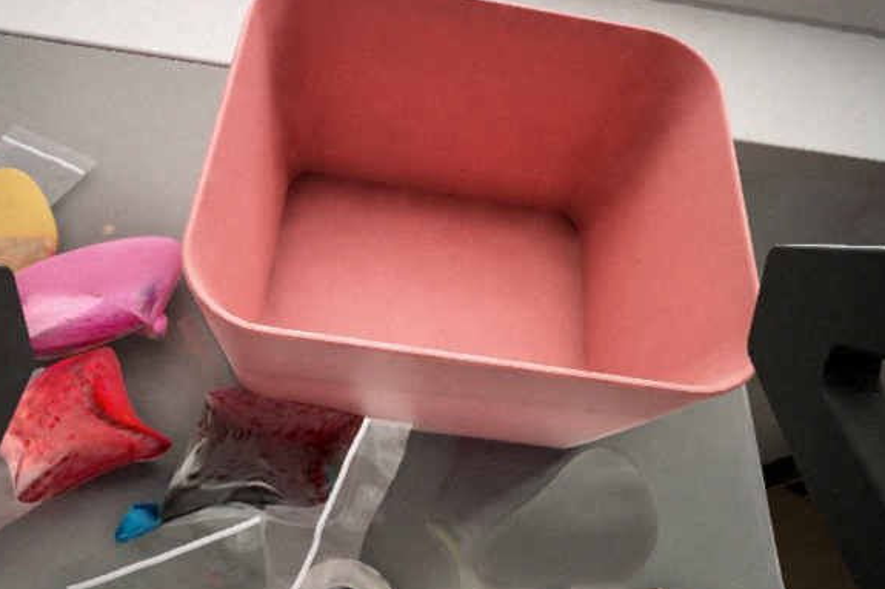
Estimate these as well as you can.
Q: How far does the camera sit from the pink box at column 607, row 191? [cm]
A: 31.6 centimetres
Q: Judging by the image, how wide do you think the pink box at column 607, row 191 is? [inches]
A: 6.8 inches
